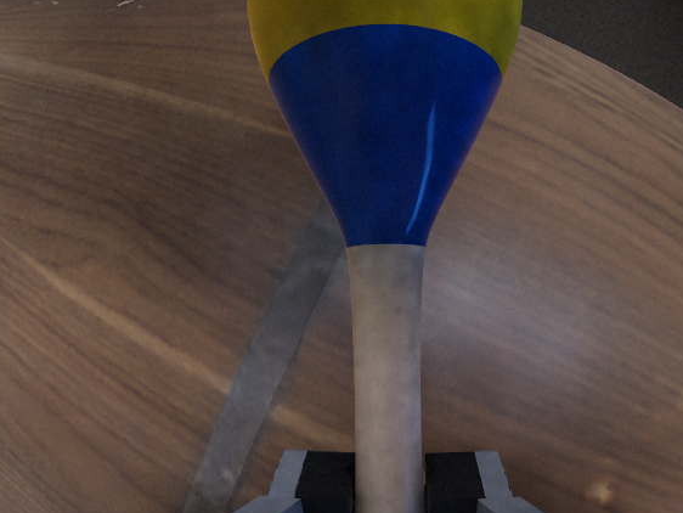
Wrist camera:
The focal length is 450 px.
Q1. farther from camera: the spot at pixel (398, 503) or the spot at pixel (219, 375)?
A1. the spot at pixel (219, 375)

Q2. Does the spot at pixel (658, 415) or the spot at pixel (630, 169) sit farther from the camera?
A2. the spot at pixel (630, 169)

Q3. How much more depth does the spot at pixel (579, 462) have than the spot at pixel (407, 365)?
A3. 82 millimetres

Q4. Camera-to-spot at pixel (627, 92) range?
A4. 188 millimetres

